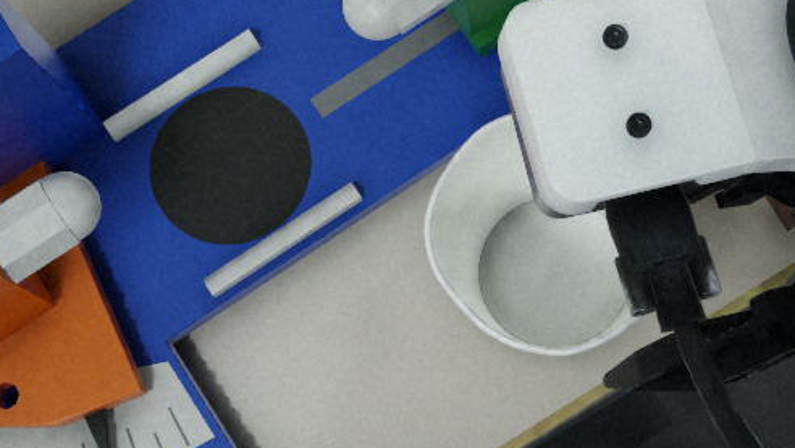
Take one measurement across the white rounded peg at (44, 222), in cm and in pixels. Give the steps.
Physical span ≈ 2.2 cm
Edge pixels: (23, 189), (64, 253)
Span in the image = √((64 - 23)² + (253 - 189)²) = 76 px
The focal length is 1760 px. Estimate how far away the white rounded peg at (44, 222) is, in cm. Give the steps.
Depth = focal length · physical span / span in the image = 1760 · 2.2 / 76 = 50.9 cm
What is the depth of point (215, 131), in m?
0.59
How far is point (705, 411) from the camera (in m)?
1.34
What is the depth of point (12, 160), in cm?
55.9
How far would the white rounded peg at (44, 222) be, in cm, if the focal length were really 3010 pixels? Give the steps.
Depth = focal length · physical span / span in the image = 3010 · 2.2 / 76 = 87.1 cm
